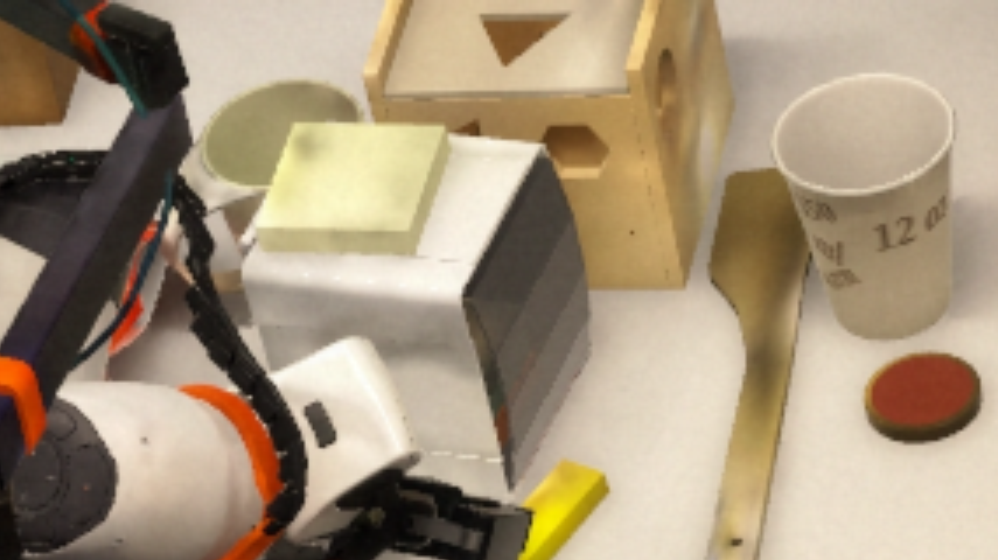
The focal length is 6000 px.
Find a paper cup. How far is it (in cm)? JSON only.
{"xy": [849, 138], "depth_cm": 292.6}
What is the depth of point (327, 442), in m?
2.64
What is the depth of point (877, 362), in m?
2.92
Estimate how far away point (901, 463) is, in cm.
286.7
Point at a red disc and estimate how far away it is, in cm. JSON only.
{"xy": [950, 383], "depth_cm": 288.7}
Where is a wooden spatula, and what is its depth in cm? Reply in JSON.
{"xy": [744, 264], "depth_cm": 298.4}
